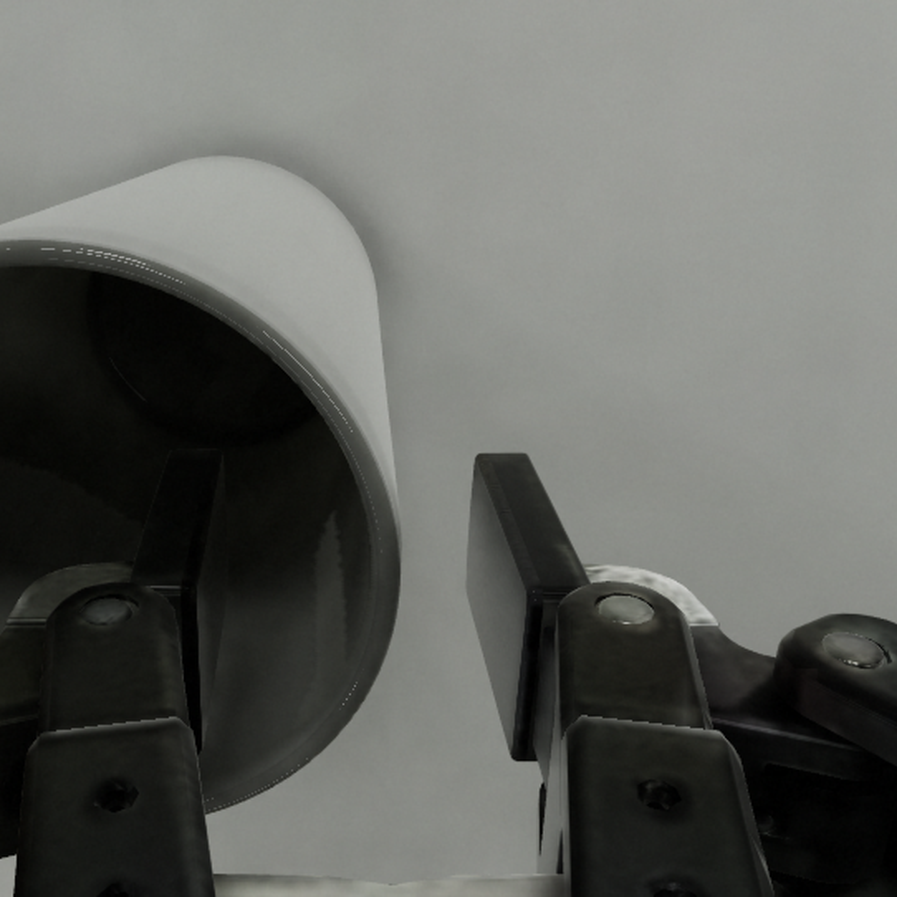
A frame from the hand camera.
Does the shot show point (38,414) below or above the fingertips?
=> In the shot, point (38,414) is above the fingertips.
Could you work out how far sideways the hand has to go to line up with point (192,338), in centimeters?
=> It's 3.2 centimeters to the left.
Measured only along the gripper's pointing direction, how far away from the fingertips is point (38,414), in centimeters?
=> Estimated 7.1 centimeters.
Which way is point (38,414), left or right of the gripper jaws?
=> Confirmed: left.
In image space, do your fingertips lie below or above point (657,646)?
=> The fingertips appear above point (657,646) in the shot.
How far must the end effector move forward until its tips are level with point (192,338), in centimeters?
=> 10.6 centimeters from the fingertips.
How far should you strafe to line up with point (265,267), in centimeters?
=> 1.1 centimeters to the left, roughly.
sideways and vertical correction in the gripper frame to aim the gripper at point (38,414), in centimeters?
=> Move the gripper 6.0 centimeters to the left and 1.4 centimeters down.
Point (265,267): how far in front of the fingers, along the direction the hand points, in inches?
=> Roughly 0.4 inches.
